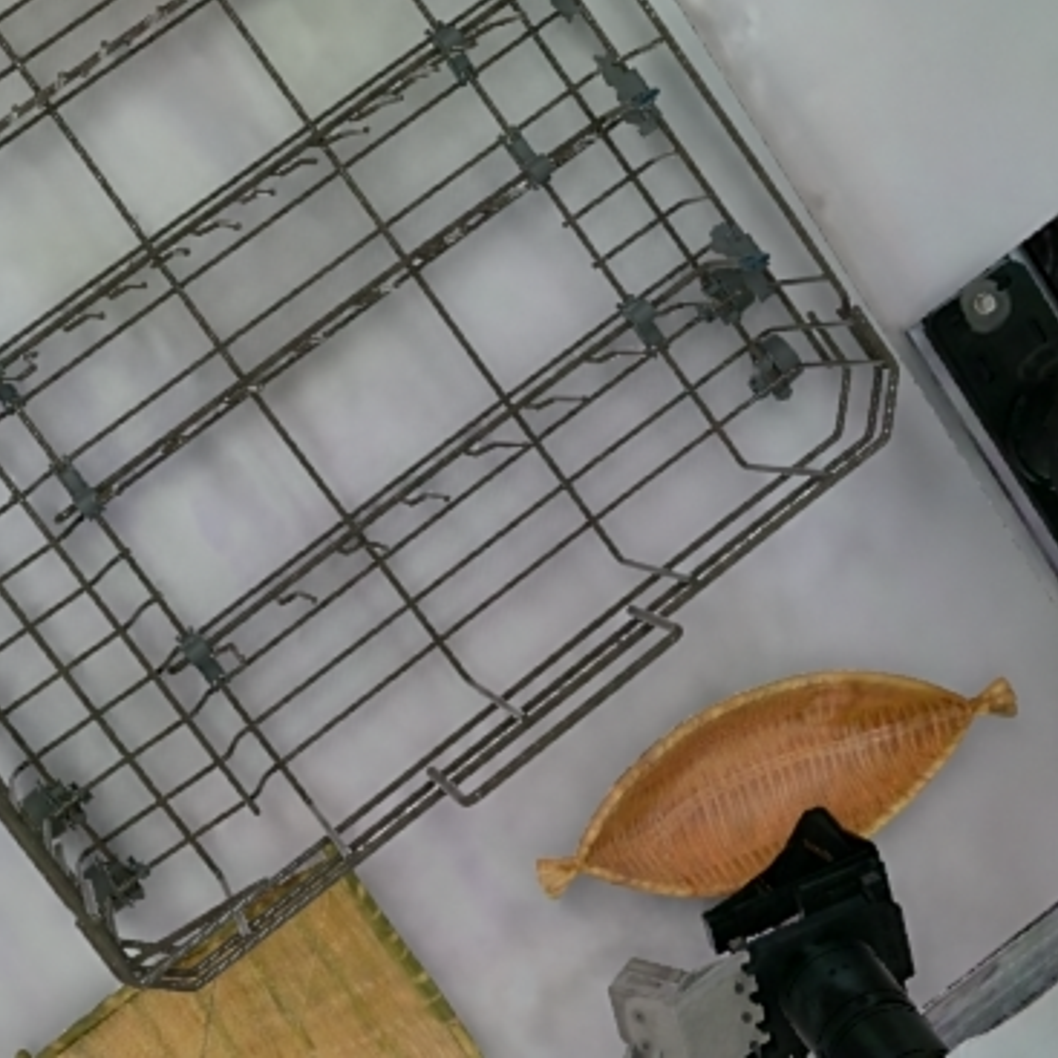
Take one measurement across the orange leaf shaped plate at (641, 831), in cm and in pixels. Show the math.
Actual size ≈ 29.2 cm
Edges: (536, 876), (1007, 680)
Apparent size = √((1007 − 536)² + (876 − 680)²) = 510 px
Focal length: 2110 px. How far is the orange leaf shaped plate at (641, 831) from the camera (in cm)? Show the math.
Distance = focal length × actual size ÷ apparent size = 2110 × 29.2 ÷ 510 = 120.8 cm
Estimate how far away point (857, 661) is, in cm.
123.3
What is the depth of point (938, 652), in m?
1.242
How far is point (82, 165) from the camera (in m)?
1.156
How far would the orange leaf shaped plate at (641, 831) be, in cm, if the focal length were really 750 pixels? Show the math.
Distance = focal length × actual size ÷ apparent size = 750 × 29.2 ÷ 510 = 42.9 cm
